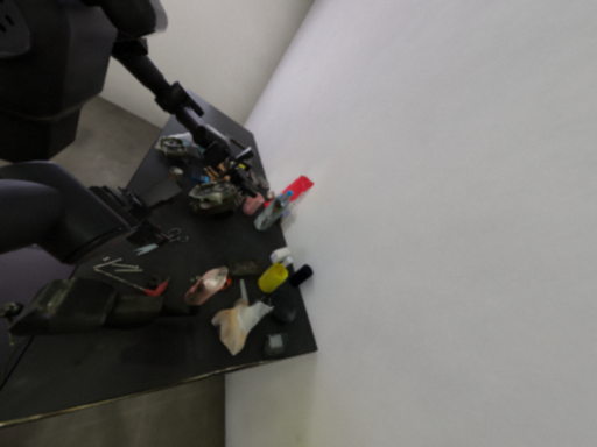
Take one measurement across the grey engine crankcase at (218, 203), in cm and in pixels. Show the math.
Physical size ≈ 18.2 cm
Edge pixels: (216, 181), (221, 220)
Size in pixels = √((221 - 216)² + (220 - 181)²) = 39 px
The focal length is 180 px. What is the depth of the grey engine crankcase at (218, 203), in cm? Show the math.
Distance from the camera = focal length · physical size / size in pixels = 180 · 18.2 / 39 = 84.0 cm
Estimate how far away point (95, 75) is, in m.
0.394
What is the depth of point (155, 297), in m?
0.454
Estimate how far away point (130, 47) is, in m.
0.519
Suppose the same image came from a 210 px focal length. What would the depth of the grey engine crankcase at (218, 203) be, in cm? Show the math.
Distance from the camera = focal length · physical size / size in pixels = 210 · 18.2 / 39 = 98.0 cm
